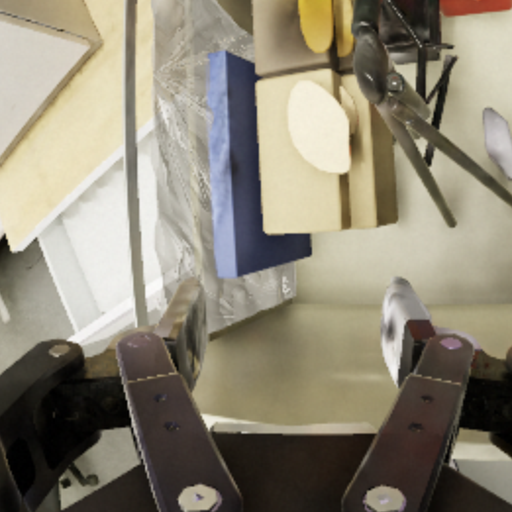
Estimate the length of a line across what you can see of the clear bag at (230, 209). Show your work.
Physical size ≈ 26.2 cm
Edges: (222, 9), (236, 321)
Size in pixels = √((236 - 222)² + (321 - 9)²) = 312 px
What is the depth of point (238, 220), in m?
0.38
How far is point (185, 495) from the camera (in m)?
0.06
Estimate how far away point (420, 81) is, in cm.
36.3
